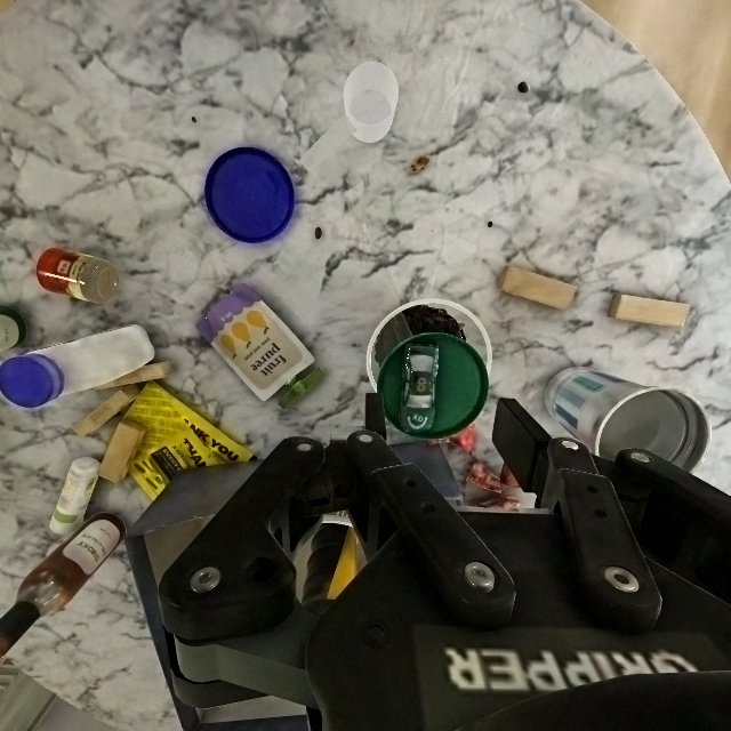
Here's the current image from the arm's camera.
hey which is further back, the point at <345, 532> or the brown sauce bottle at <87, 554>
brown sauce bottle at <87, 554>

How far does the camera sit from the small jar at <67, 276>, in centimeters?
35.7

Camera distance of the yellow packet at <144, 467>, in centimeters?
45.5

